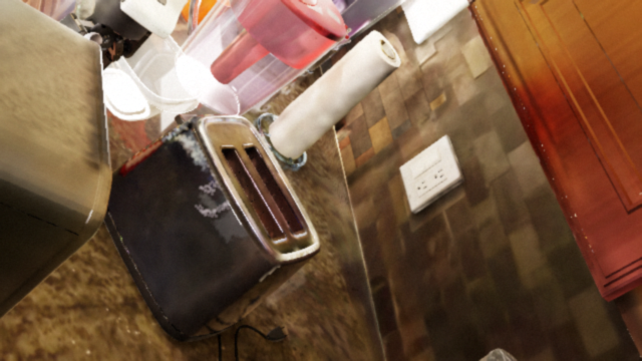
the black toaster at (191, 201) or the white paper towel roll at (290, 138) farther away: white paper towel roll
point (397, 134) or point (62, 119) farther away: point (397, 134)
point (324, 247) or point (34, 177) farther away: point (324, 247)
